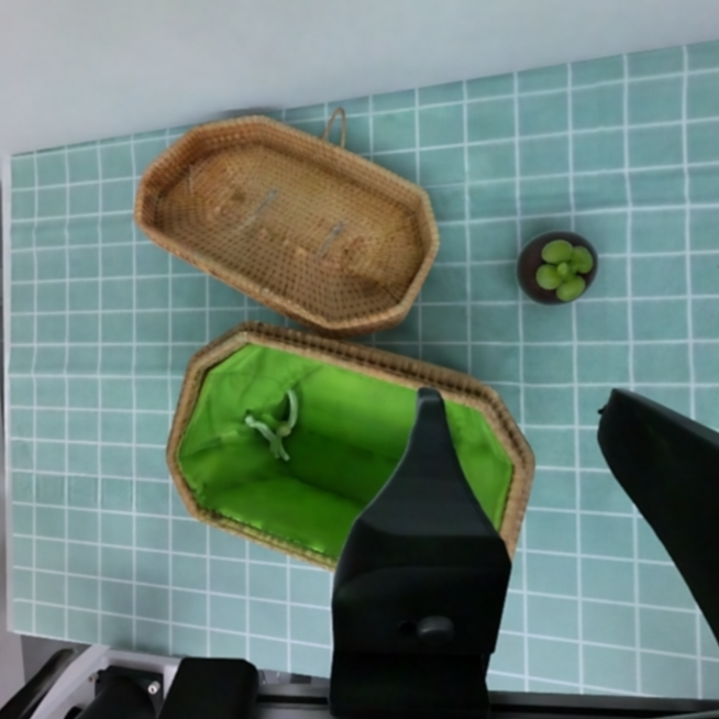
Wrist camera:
The direct distance between the dark purple mangosteen fruit seen at (573, 270) and the brown wicker basket lid seen at (256, 192) works out to 29.1 cm.
The actual distance between pixel (69, 617) and pixel (185, 446) is close to 35.7 cm.
The distance separating pixel (434, 634) and pixel (183, 290) is roughly 44.1 cm.
The photo places pixel (704, 457) at a depth of 8.5 cm.
